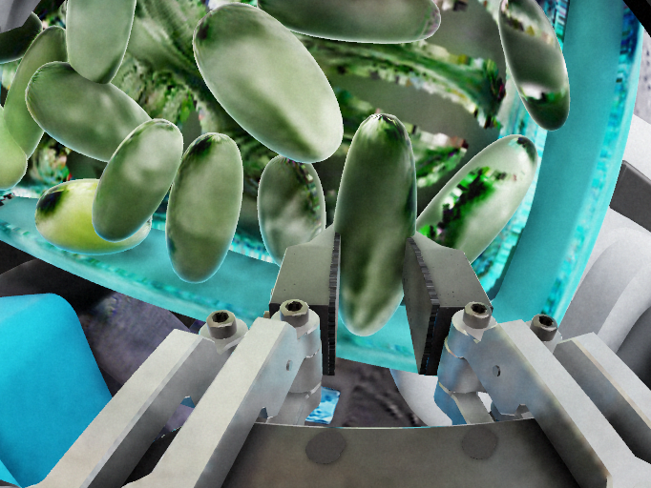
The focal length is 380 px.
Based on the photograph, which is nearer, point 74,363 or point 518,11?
point 518,11

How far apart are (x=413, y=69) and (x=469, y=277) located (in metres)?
0.10

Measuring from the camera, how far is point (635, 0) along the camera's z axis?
0.031 feet

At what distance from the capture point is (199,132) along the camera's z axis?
165mm

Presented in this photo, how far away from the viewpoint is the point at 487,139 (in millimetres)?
158

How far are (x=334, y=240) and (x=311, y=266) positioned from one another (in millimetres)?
18

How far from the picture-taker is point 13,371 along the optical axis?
0.11 metres

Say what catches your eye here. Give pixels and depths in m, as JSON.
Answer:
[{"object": "cucumber", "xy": [387, 225], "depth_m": 0.104}]

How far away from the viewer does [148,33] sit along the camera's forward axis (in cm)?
15.5

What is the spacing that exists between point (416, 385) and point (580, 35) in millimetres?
412

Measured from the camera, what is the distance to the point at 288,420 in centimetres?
6.6

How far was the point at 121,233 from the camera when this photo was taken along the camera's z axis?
11.6 cm

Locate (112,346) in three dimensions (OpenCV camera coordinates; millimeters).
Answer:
(-127, 61, 196)

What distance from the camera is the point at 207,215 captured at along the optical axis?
0.13 meters

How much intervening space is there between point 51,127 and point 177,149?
72 mm

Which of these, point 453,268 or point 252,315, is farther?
point 252,315

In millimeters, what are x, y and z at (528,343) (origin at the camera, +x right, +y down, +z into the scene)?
(30, 15, 50)
